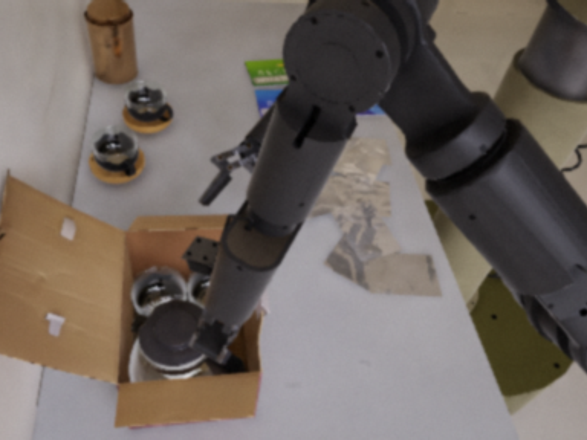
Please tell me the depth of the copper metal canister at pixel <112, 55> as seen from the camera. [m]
Depth: 1.006 metres.

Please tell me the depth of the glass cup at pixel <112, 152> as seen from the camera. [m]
Depth: 0.902 metres.

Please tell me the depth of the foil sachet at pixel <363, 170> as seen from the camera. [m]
Depth: 0.971 metres.

